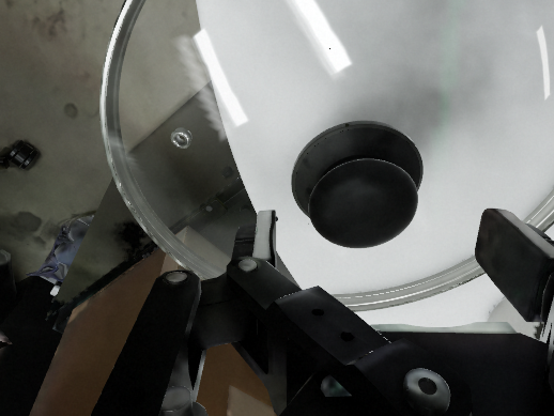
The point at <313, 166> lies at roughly 19.3cm from the camera.
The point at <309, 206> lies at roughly 18.8cm from the camera.
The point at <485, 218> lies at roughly 15.6cm from the camera.
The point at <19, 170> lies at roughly 106.8cm from the camera.
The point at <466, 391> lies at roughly 7.0cm from the camera.
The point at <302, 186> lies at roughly 20.1cm from the camera.
